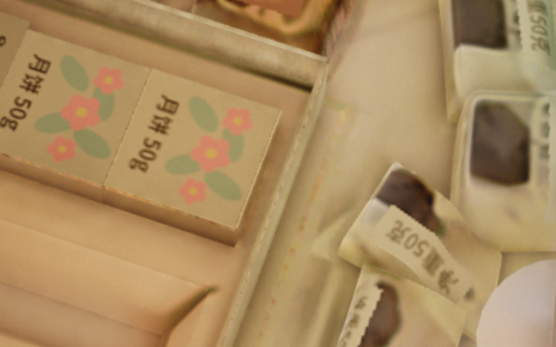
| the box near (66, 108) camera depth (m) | 1.27 |
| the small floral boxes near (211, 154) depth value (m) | 1.26 |
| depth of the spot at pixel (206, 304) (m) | 1.24 |
